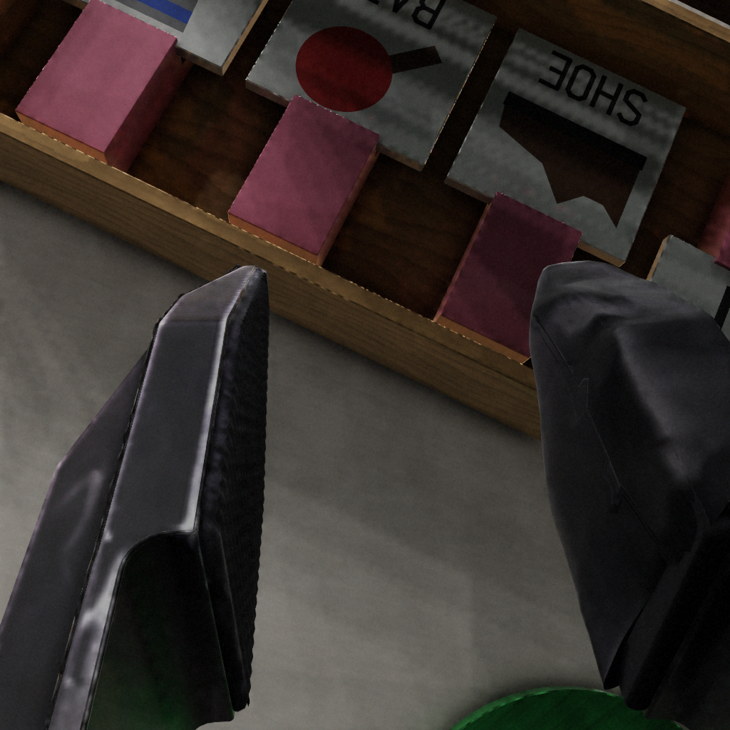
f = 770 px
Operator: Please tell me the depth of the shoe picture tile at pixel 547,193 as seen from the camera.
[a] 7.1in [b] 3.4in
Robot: [a] 7.1in
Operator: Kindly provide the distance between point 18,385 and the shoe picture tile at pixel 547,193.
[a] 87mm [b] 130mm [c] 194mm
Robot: [b] 130mm
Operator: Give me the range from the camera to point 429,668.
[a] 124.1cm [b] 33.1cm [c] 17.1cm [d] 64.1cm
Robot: [c] 17.1cm
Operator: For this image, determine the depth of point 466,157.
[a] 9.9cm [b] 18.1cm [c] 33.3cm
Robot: [b] 18.1cm
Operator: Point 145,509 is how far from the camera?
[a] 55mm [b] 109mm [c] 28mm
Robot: [a] 55mm
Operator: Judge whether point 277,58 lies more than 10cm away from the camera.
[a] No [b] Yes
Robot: [b] Yes
